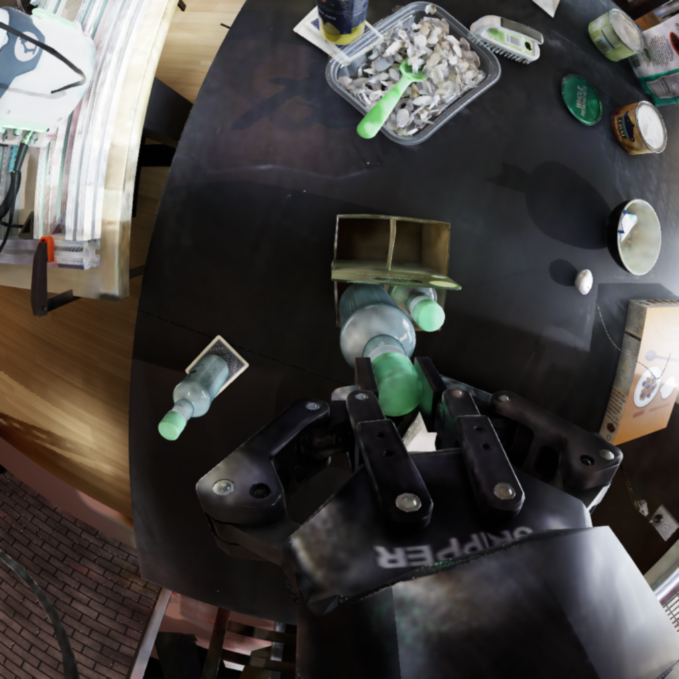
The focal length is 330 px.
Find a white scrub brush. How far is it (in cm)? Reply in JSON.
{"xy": [506, 29], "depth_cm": 25.2}
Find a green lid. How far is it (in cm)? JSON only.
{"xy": [577, 101], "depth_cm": 32.2}
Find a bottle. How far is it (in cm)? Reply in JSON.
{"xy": [375, 326], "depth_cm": 20.0}
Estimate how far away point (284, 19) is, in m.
0.300
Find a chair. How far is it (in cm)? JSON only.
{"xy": [274, 636], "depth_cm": 92.2}
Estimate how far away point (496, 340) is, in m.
0.459
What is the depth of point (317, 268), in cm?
42.4
